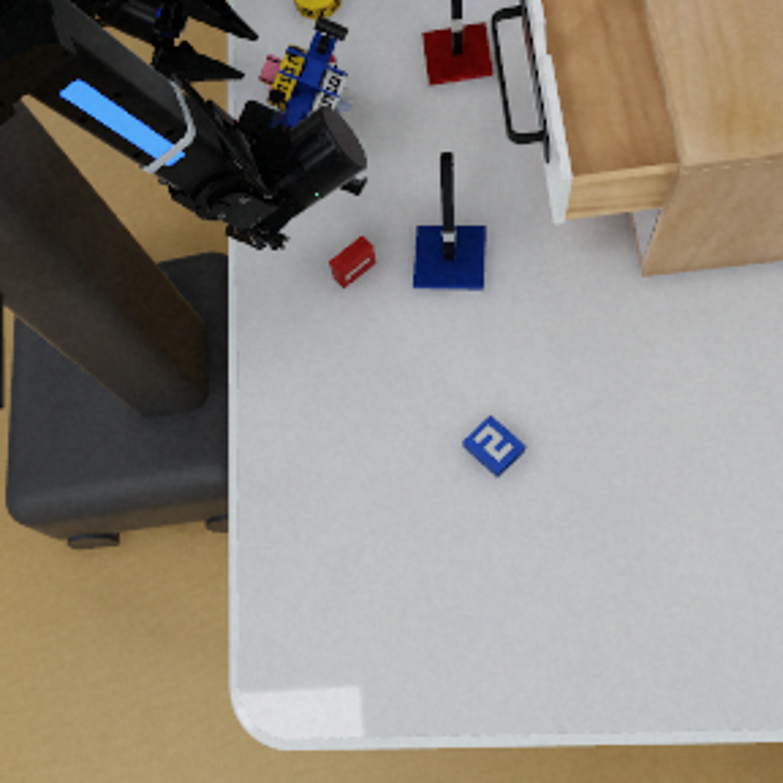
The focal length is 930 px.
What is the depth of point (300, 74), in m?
0.940
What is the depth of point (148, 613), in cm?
172.7
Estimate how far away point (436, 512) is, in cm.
93.5
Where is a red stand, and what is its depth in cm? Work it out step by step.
Pixel: (458, 55)
Edges: (451, 12), (461, 81)
Span in pixels = √((461 - 451)² + (81 - 12)²) = 70 px
Real span ≈ 8.1 cm
Distance from the camera = focal length · real span / span in pixels = 930 · 8.1 / 70 = 107.6 cm
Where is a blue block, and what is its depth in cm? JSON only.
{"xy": [504, 447], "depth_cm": 92.5}
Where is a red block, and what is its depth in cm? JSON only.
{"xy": [352, 259], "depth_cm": 101.1}
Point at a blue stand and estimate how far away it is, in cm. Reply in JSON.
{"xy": [444, 259], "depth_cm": 102.1}
